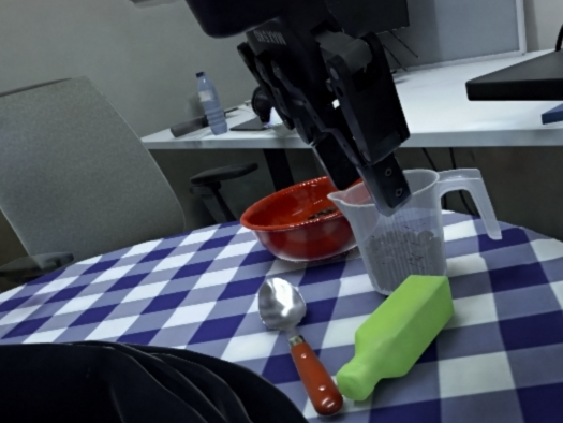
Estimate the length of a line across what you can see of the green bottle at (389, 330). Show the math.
Actual span ≈ 4.3 cm
Edge pixels: (372, 314), (418, 358)
Span in pixels = √((418 − 372)² + (358 − 314)²) = 64 px
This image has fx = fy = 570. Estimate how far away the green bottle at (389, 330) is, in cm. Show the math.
Distance = focal length × actual span ÷ span in pixels = 570 × 4.3 ÷ 64 = 38.3 cm
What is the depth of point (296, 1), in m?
0.252
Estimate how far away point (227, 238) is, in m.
0.747
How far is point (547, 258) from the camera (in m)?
0.466
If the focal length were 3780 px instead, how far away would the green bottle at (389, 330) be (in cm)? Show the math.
Distance = focal length × actual span ÷ span in pixels = 3780 × 4.3 ÷ 64 = 254.0 cm
